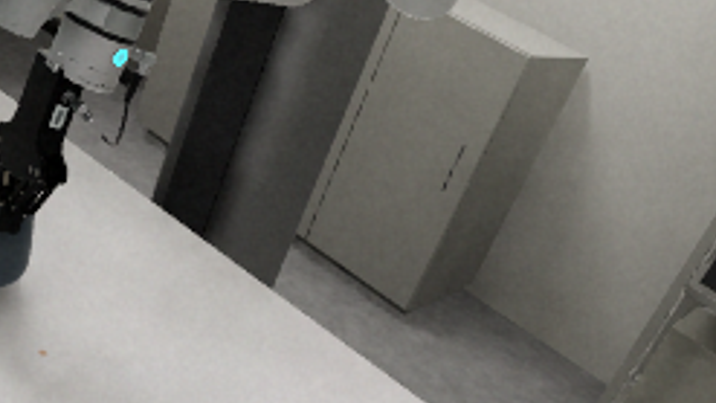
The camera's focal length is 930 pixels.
the spot at pixel [447, 73] distance to camera:
255 centimeters
the spot at pixel [439, 100] z-depth:
258 centimeters
Distance (the spot at pixel [192, 355], the spot at pixel [360, 247]):
193 centimeters
the spot at pixel [189, 169]/the spot at pixel [410, 207] farther from lens:
the spot at pixel [410, 207]
farther from camera (the spot at pixel [384, 59] vs the spot at pixel [192, 355]):
the spot at pixel [384, 59]
viewer distance to the spot at pixel [360, 247]:
277 centimeters
straight-line distance the spot at pixel [410, 207] to the spot at pixel [447, 73]:
39 centimeters
the spot at pixel [439, 100] / the spot at pixel [384, 59] distance:
21 centimeters
